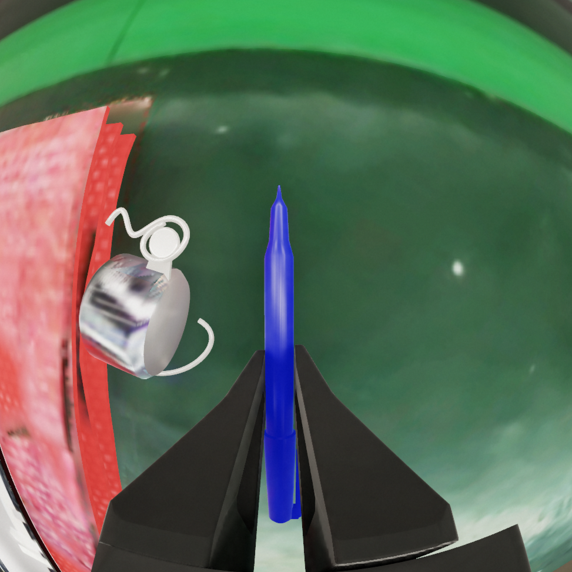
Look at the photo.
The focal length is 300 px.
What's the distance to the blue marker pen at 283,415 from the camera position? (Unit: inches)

4

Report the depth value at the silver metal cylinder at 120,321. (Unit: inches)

3

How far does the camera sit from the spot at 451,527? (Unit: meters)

0.03

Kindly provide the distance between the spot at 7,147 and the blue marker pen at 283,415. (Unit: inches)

8

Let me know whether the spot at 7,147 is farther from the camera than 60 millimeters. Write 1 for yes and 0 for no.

1

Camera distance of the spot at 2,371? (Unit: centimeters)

9

